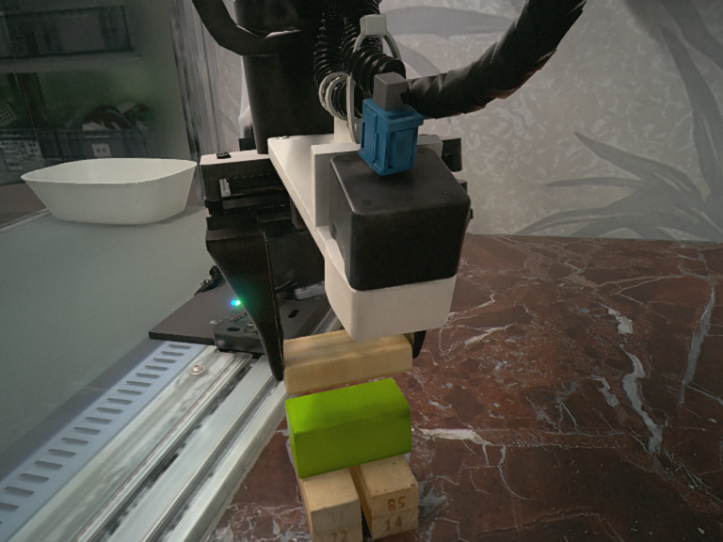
So how far away from us is the green block near [358, 425] in this picture? Round it.

Its depth is about 28 cm.

Checking: how far is pixel [272, 100] from my camera right now? Round it.

Maybe 21 cm.

From where this photo was taken, how far away is the wood block near [399, 490]? Round it.

27 cm or so.

Measured from the camera, is pixel [385, 285] farther than the white tub near [147, 182]?

nope

